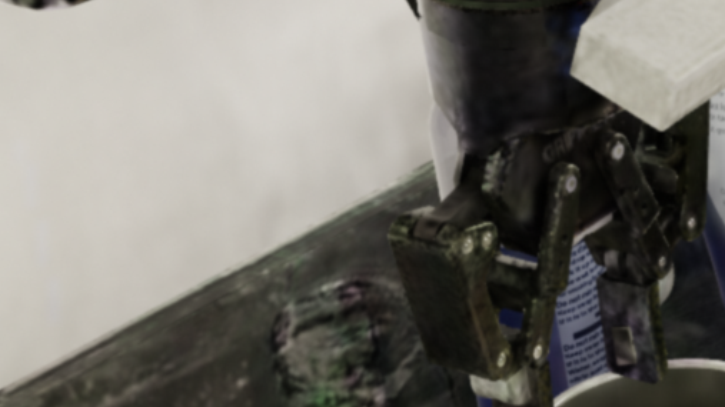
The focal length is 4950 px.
point (591,263) distance to camera: 6.3 ft.
range point (591,263) to point (116,363): 0.6 ft.
point (116,363) depth from viewpoint: 6.1 ft.
measured depth of point (403,177): 6.5 ft.
depth difference (point (325,234) farther than point (501,382)): 1.0 ft.
